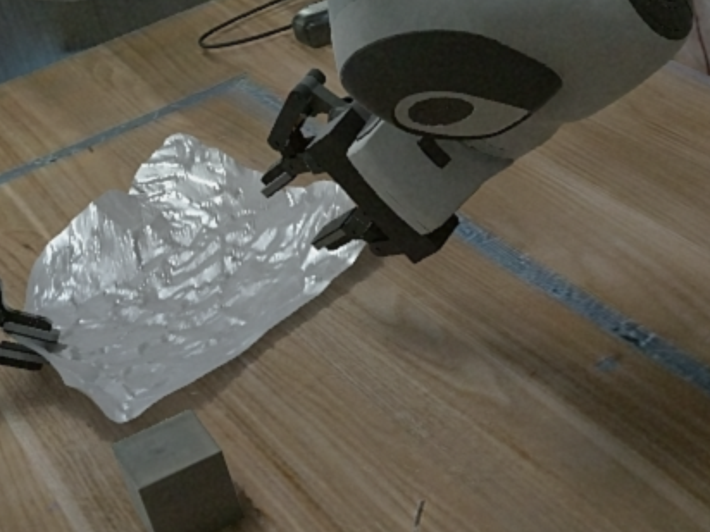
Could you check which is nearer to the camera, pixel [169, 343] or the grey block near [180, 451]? grey block near [180, 451]
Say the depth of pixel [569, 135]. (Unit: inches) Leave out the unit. 49.1
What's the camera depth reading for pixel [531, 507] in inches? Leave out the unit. 34.8
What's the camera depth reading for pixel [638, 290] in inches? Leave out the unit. 41.1
